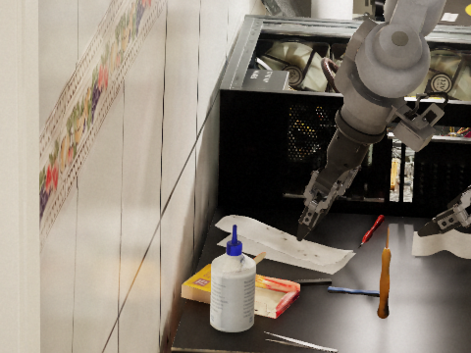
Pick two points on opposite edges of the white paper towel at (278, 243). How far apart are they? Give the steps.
Actual span: about 19.7 cm
Edge pixels: (216, 226), (345, 263)
Span in the image = sqrt((345 - 216)^2 + (263 - 226)^2) = 134 px
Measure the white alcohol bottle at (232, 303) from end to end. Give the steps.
Actual span: about 10.6 cm
Edge pixels: (232, 332), (233, 256)
Span in the image = sqrt((233 - 232)^2 + (332 - 256)^2) = 76 px
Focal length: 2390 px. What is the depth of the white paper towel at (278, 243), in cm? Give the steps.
Distance = focal length * actual span / span in the image = 2390 * 19.7 / 134 = 351.4 cm
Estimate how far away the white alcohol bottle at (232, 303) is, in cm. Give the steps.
Distance = focal length * actual span / span in the image = 2390 * 10.6 / 76 = 333.3 cm
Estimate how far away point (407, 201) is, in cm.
363.3
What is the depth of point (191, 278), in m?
3.36
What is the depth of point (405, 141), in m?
3.10
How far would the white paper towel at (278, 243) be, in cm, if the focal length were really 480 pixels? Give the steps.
Distance = focal length * actual span / span in the image = 480 * 19.7 / 134 = 70.6 cm
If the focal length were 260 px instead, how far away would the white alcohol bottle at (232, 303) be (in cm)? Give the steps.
Distance = focal length * actual span / span in the image = 260 * 10.6 / 76 = 36.3 cm
